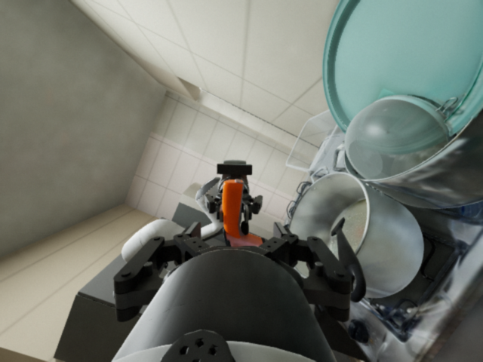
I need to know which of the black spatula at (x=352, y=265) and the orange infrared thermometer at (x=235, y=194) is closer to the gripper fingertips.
orange infrared thermometer

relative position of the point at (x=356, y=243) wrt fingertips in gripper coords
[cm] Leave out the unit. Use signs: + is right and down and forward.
(32.5, 14.0, 24.9)

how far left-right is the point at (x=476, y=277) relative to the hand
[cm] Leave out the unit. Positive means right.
40.2

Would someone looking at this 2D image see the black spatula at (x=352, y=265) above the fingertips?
no

